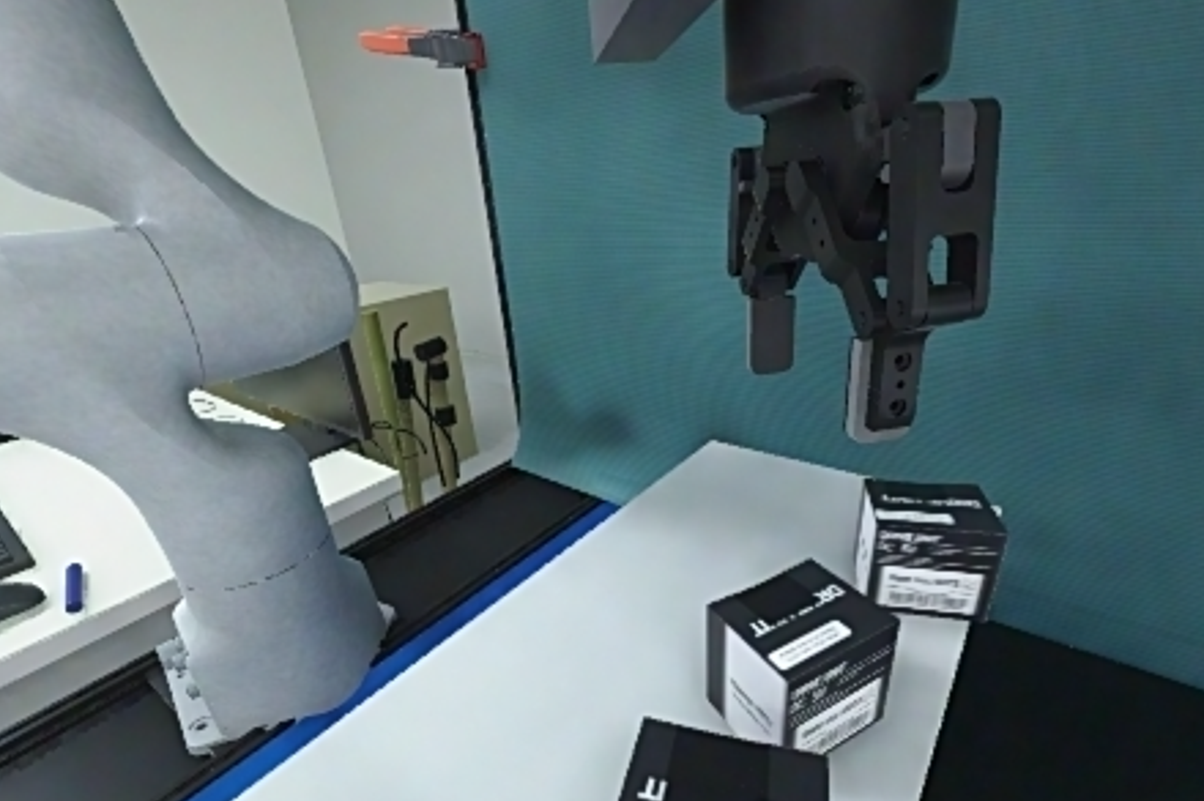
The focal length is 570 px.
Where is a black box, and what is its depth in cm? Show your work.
Location: (948, 550)
Edge pixels: (923, 614), (937, 484)
Span in the image = sqrt((937 - 923)**2 + (614 - 484)**2) = 131 px
Real span ~ 6.8 cm
Distance = focal length * real span / span in the image = 570 * 6.8 / 131 = 29.6 cm
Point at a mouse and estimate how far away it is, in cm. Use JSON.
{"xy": [12, 600], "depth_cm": 65.6}
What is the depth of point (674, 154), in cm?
55.7
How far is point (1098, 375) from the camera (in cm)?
42.2
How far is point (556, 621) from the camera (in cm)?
30.7
